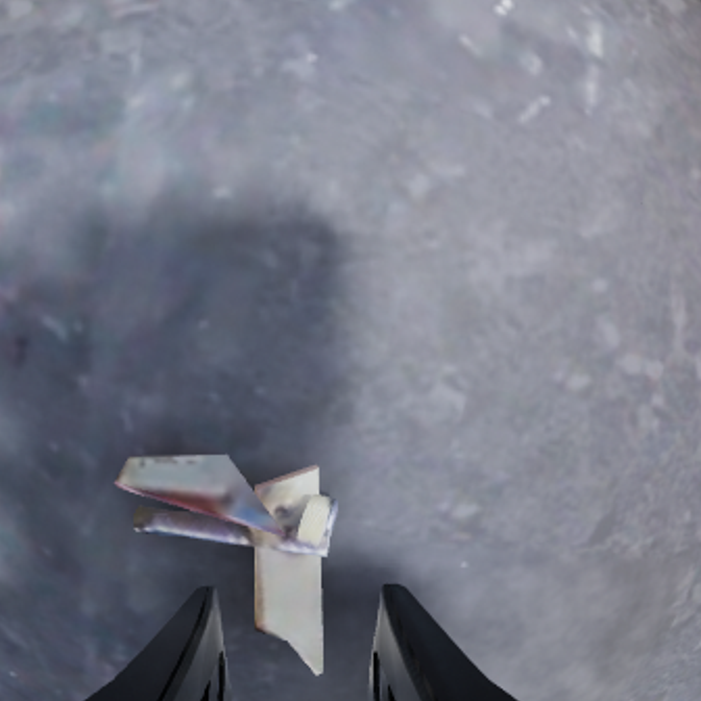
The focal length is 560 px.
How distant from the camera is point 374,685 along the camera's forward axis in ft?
0.267

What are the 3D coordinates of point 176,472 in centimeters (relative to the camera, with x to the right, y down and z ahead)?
(-2.9, 2.0, 8.7)

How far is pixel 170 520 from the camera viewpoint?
0.088 metres

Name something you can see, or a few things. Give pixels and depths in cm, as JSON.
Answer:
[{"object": "cream angled plate", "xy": [286, 620], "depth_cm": 9.5}]

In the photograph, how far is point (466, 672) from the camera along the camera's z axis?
0.201 feet

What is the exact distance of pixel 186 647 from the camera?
0.218ft

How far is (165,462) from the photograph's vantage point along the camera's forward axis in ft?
0.286

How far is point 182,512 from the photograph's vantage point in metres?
0.090

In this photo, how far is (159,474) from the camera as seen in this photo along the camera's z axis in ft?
0.282

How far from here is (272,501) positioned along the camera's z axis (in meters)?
0.090
